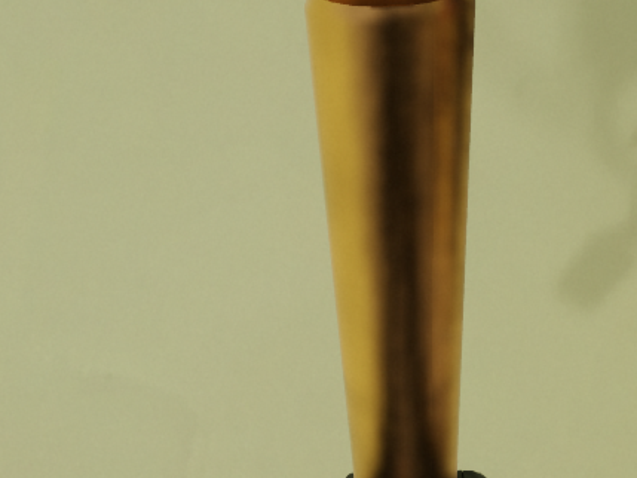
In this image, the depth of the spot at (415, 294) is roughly 0.056 m.
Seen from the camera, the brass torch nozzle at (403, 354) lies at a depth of 0.060 m.
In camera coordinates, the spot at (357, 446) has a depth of 0.072 m.
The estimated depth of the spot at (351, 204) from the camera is 0.053 m.
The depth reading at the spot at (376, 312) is 0.058 m.
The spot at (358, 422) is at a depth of 0.069 m.
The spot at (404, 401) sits 0.064 m from the camera.
